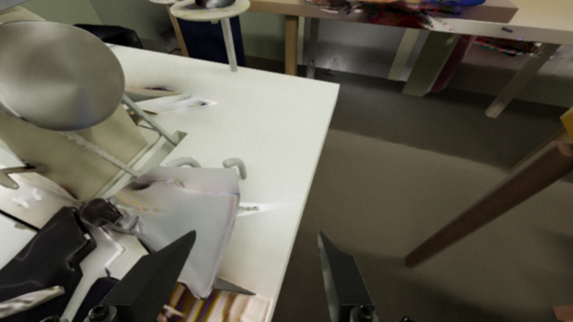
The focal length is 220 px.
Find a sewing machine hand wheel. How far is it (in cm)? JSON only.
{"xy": [52, 83], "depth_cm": 15.1}
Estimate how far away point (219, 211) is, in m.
0.21
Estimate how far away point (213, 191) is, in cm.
22.3
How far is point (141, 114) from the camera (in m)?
0.27
